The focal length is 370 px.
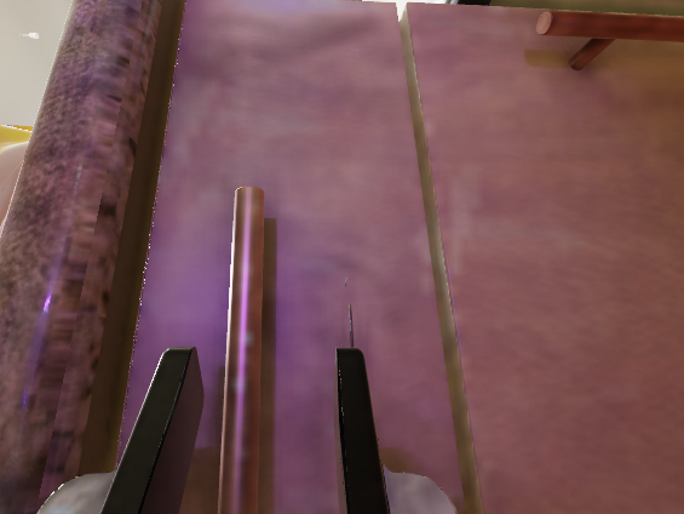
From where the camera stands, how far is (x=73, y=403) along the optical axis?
0.108 m

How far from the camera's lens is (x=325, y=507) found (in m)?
0.138

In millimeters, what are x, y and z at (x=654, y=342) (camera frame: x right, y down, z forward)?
(121, 29, 168)

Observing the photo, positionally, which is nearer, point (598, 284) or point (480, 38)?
point (598, 284)

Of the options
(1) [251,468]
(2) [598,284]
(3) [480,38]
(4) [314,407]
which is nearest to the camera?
(1) [251,468]

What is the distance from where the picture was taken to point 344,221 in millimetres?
159

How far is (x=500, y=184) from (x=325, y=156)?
0.265 ft

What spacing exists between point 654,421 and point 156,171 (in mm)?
222

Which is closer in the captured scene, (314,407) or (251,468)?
(251,468)

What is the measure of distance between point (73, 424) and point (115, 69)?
122 millimetres

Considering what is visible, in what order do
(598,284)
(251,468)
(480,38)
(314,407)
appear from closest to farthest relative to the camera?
(251,468)
(314,407)
(598,284)
(480,38)

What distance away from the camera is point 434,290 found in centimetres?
16.0

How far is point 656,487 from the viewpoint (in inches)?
6.13

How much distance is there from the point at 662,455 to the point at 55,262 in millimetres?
219

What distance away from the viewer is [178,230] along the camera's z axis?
14.5cm

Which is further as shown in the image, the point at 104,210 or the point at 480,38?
the point at 480,38

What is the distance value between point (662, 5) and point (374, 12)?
20.6 centimetres

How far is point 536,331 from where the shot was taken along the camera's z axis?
0.526 ft

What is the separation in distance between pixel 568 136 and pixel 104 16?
218mm

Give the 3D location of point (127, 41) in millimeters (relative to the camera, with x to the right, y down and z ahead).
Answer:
(-89, -89, 128)

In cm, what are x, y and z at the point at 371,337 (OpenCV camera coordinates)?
(0.9, 2.8, 15.1)

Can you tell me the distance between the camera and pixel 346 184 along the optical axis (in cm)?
16.3

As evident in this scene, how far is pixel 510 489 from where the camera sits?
0.147m
